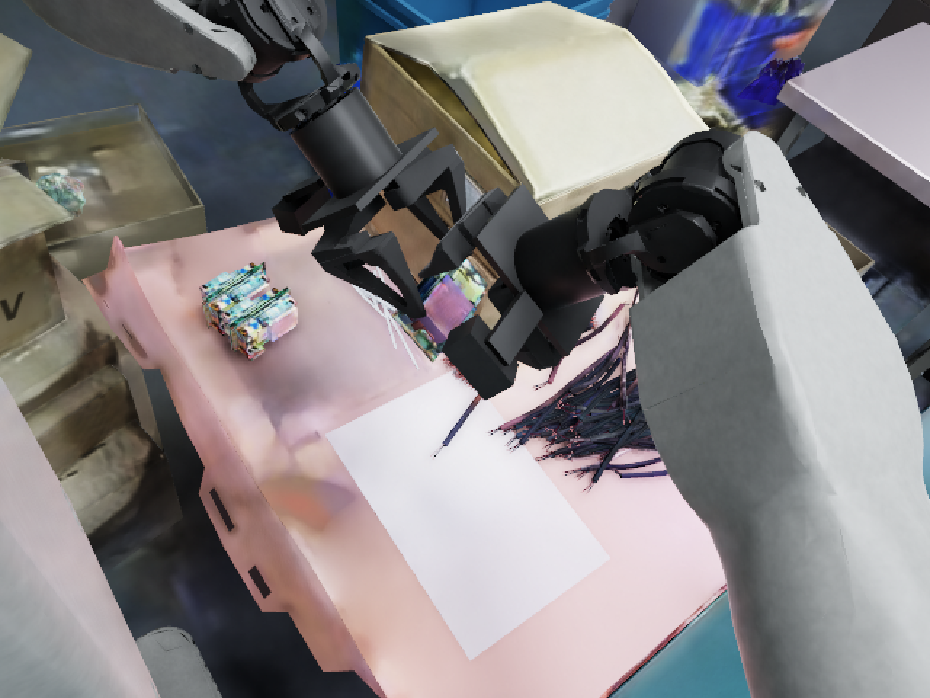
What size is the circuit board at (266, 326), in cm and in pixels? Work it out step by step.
Physical span ≈ 8.9 cm
Edges: (234, 348), (296, 307)
Apparent span = √((296 − 234)² + (348 − 307)²) = 74 px
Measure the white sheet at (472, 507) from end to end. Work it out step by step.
Physical span ≈ 29.3 cm
Edges: (398, 397), (540, 609)
Apparent span = √((540 − 398)² + (609 − 397)²) = 255 px
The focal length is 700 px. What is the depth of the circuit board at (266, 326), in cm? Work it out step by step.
Distance from the camera = focal length × physical span / apparent span = 700 × 8.9 / 74 = 84.2 cm
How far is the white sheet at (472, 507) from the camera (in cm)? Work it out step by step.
Distance from the camera = focal length × physical span / apparent span = 700 × 29.3 / 255 = 80.4 cm
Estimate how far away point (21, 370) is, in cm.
111.2
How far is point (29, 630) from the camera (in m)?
0.13
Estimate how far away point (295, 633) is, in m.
1.39
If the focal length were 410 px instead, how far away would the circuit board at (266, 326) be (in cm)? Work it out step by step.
Distance from the camera = focal length × physical span / apparent span = 410 × 8.9 / 74 = 49.3 cm
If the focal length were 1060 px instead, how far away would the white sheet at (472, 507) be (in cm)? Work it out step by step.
Distance from the camera = focal length × physical span / apparent span = 1060 × 29.3 / 255 = 121.8 cm
